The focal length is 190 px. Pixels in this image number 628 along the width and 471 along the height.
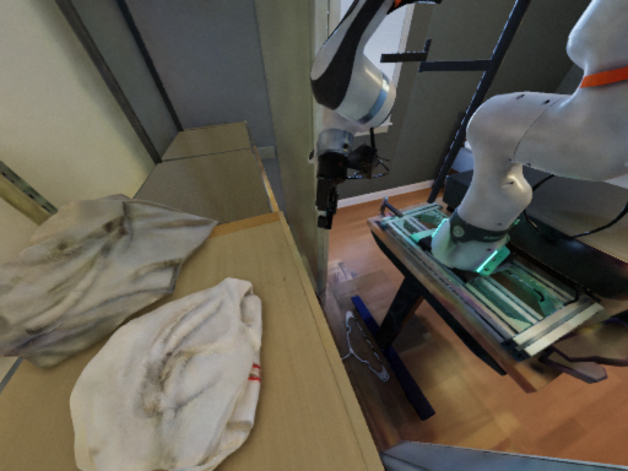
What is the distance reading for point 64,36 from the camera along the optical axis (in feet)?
1.742

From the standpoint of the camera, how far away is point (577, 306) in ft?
1.492

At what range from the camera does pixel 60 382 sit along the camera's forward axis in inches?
10.16

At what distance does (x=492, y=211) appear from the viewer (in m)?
0.408

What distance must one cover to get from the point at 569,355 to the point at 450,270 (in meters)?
0.255

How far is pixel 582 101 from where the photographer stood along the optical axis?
0.883 feet

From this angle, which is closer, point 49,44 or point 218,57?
point 49,44

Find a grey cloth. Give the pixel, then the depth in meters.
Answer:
(76, 253), 0.306 meters

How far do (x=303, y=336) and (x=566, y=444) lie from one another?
1563 millimetres

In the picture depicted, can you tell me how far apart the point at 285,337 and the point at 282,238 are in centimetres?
22.1

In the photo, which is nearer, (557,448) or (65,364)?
(65,364)

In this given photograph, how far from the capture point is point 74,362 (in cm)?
27.5

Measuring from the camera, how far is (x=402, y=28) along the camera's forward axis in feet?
4.563

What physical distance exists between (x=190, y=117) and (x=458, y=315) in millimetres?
1785

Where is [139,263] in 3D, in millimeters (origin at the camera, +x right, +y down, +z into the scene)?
(-315, 50, 335)

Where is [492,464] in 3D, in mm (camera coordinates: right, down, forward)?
(356, 456, 370)

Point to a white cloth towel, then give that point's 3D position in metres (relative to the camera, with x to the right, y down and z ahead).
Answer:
(172, 361), at (-0.163, 0.145, 0.214)

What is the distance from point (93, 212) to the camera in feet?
1.141
